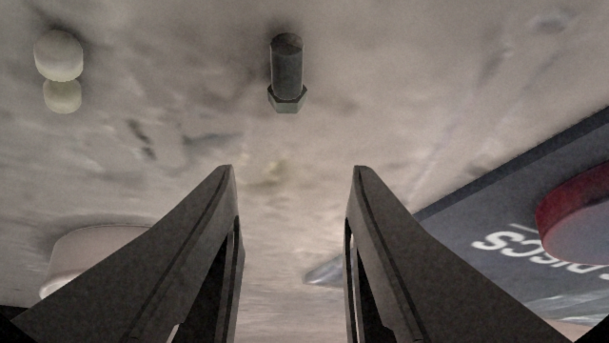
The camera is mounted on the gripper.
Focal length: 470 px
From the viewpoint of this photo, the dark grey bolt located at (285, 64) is 4.8 inches away.
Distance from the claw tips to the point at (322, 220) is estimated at 4.9 inches.
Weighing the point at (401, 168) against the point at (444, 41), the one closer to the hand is the point at (444, 41).
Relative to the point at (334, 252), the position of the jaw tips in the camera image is higher.
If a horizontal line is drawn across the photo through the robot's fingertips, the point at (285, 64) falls above it.
